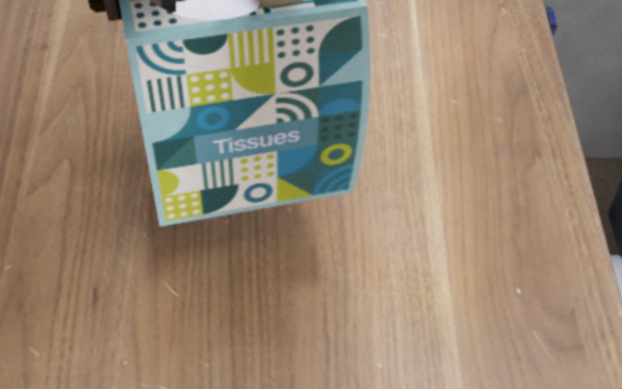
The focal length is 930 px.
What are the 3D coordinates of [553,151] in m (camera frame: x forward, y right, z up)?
(0.665, 0.175, 0.031)

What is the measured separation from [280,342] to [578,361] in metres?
0.181

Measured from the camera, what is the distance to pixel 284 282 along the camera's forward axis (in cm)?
59.2

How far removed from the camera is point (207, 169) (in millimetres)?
478

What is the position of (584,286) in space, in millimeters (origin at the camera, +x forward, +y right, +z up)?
(592, 176, -59)

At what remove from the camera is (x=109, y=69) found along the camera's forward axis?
2.342 feet

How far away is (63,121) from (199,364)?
228mm

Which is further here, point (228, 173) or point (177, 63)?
point (228, 173)

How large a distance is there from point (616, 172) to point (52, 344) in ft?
4.812

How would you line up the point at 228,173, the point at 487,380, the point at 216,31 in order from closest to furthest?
the point at 216,31 < the point at 228,173 < the point at 487,380

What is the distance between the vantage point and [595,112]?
1740 mm

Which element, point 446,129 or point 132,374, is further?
point 446,129

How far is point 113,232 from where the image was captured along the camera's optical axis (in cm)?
61.7

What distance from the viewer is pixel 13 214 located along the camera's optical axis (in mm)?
626

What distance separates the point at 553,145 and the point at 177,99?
33.3 centimetres

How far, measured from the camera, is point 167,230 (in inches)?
24.32

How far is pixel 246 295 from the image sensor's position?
586mm

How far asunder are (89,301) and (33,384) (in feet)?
0.203

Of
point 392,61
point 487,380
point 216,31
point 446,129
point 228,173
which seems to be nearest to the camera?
point 216,31

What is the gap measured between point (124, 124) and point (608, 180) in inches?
52.42

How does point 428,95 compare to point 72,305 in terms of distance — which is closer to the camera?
point 72,305

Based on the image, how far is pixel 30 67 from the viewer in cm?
71.5

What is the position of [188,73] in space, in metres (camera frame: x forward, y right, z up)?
(0.426, -0.056, 0.055)
